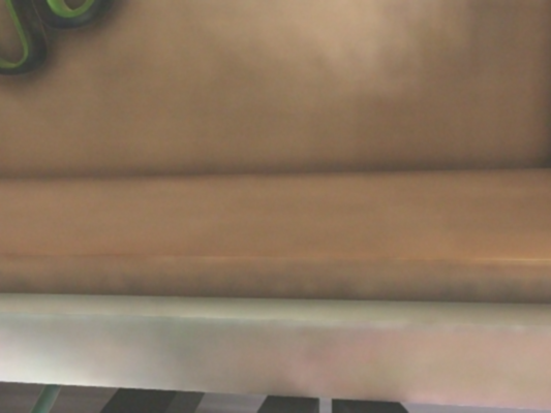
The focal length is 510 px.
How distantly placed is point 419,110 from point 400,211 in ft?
0.21

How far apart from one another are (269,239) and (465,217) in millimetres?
54

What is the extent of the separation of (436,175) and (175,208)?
0.10 m

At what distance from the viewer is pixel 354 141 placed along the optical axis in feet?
0.67

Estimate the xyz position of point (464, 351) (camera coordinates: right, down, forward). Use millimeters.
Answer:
(39, 30, 102)

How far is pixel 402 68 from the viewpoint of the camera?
0.633ft

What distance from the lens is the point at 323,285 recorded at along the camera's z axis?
0.380 ft

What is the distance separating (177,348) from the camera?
0.12m

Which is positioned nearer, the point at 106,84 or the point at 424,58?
the point at 424,58

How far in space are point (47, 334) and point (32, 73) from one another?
0.14m

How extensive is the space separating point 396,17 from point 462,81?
1.37 inches

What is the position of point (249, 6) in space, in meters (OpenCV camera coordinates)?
(-0.010, -0.078, 0.198)

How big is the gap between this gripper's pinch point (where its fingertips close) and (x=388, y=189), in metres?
0.07

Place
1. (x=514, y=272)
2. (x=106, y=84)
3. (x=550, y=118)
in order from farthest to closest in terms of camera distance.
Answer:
(x=106, y=84) → (x=550, y=118) → (x=514, y=272)

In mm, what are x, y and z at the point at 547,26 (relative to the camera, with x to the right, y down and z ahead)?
(98, -65, 180)

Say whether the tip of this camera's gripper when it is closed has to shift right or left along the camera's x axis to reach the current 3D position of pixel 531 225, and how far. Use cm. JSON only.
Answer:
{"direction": "right", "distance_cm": 5.1}

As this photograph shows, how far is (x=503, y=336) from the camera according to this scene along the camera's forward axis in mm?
100

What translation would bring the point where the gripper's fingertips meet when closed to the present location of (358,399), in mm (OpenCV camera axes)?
(4, -6, -34)

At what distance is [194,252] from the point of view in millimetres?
123

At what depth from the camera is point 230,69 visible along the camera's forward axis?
205 millimetres

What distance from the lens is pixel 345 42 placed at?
19.4 cm

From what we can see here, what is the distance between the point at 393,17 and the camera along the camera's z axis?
0.620 ft

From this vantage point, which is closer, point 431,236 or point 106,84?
point 431,236

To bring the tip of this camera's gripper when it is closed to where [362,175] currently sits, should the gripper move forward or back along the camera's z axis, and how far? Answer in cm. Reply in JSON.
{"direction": "forward", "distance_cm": 5.6}

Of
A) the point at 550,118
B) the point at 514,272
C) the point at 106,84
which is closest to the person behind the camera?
the point at 514,272

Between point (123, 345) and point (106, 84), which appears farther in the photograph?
point (106, 84)

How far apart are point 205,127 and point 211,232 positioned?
87mm
